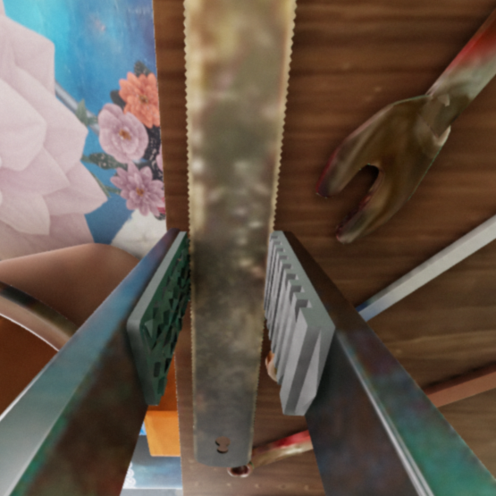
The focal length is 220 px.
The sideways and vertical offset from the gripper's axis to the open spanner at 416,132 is 2.5 inches right and 1.5 inches up.
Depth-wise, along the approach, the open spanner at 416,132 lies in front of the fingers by 1.0 inches.
